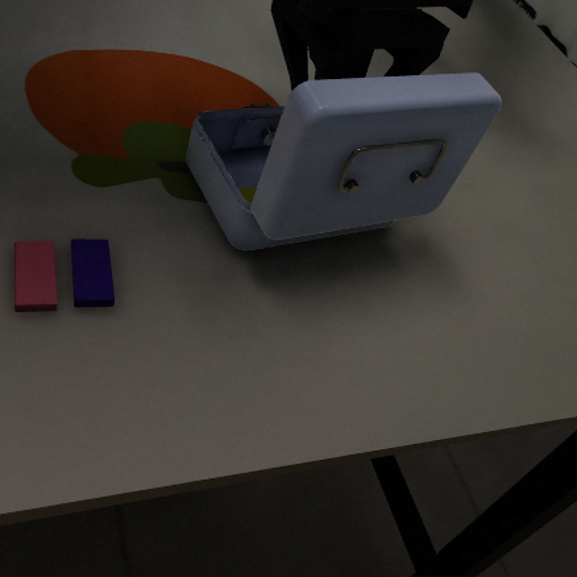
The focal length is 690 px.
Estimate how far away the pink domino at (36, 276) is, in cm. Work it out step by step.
Real size ≈ 2.1 cm
Opposite edges: (14, 276), (56, 276)
Size in pixels = 56 − 14 = 42 px
Depth = focal length × real size ÷ size in pixels = 690 × 2.1 ÷ 42 = 34.5 cm
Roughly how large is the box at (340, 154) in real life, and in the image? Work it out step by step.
Real size ≈ 17.6 cm
Opposite edges: (196, 179), (487, 129)
Size in pixels = √((487 − 196)² + (179 − 129)²) = 295 px
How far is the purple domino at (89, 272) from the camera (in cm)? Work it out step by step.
Real size ≈ 2.1 cm
Opposite edges: (72, 273), (111, 271)
Size in pixels = √((111 − 72)² + (273 − 271)²) = 39 px
Depth = focal length × real size ÷ size in pixels = 690 × 2.1 ÷ 39 = 37.2 cm
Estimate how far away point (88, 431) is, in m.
0.320
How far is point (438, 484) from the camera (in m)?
1.217
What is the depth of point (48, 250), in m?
0.376
